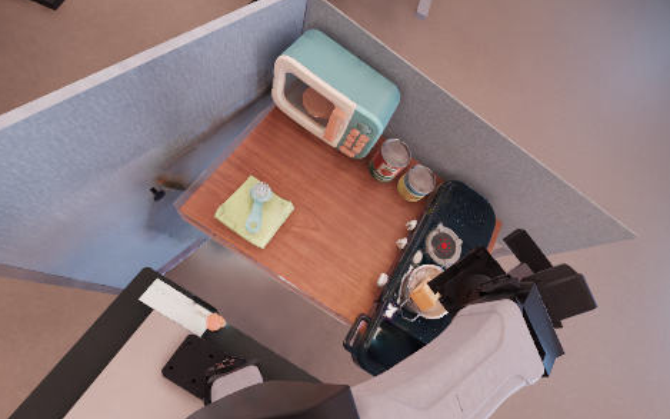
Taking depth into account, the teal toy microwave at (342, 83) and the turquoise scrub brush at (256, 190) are 25.3 cm apart.
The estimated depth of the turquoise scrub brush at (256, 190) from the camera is 62.9 cm.
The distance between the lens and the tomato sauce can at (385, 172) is 67.7 cm.
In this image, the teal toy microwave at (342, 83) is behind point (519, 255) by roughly 18.1 cm.
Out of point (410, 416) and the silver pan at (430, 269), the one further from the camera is the silver pan at (430, 269).
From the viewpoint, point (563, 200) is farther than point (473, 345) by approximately 40.0 cm.
